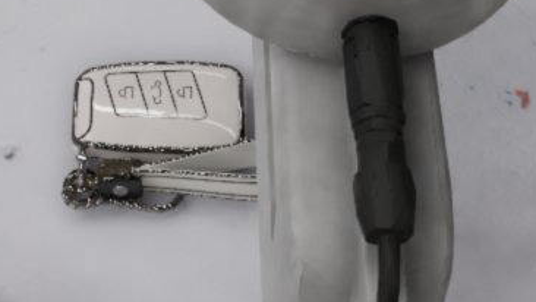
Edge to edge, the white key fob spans 67 mm.
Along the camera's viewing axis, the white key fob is 361 mm out.
